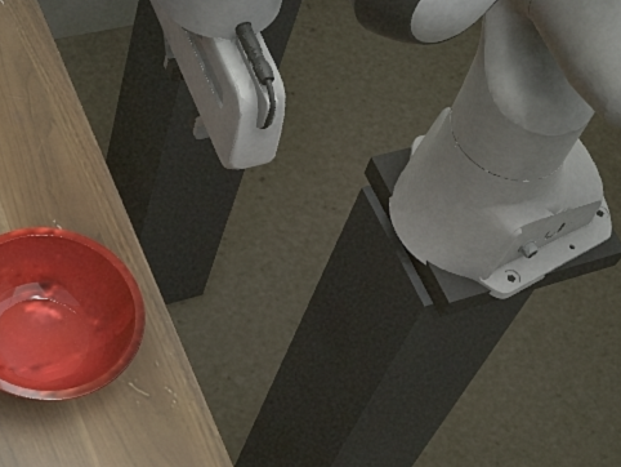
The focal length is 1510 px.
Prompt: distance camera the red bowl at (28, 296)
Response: 1.32 m

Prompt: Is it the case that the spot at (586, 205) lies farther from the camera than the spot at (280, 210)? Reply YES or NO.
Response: NO

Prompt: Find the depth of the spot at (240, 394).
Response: 2.31 m

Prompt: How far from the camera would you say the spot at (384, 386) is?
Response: 1.56 m

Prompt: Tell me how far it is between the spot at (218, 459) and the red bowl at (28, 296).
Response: 0.22 m

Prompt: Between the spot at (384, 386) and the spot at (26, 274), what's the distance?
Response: 0.42 m

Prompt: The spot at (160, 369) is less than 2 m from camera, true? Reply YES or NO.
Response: YES

